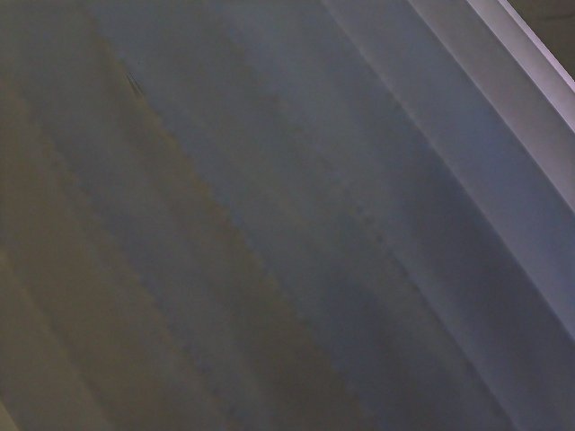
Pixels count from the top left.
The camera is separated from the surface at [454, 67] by 5.0 in.
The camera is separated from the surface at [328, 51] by 4.7 in.
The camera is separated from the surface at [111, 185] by 4.4 in.
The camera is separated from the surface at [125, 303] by 4.3 in.
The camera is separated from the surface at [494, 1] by 6.1 in.
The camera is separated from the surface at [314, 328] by 4.1 in.
